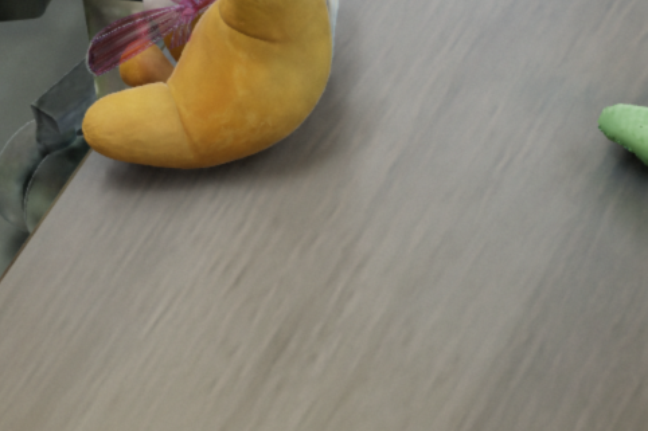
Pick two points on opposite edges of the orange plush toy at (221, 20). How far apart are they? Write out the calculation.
Real size ~ 5.1 cm
Opposite edges: (109, 24), (337, 16)
Apparent size = sqrt((337 - 109)**2 + (24 - 16)**2) = 228 px
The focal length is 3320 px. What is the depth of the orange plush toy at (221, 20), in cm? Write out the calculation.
Depth = focal length * real size / apparent size = 3320 * 5.1 / 228 = 74.3 cm
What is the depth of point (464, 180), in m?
0.70
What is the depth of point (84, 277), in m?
0.69
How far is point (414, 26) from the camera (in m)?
0.75
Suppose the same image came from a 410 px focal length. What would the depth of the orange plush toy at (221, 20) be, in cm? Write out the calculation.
Depth = focal length * real size / apparent size = 410 * 5.1 / 228 = 9.2 cm
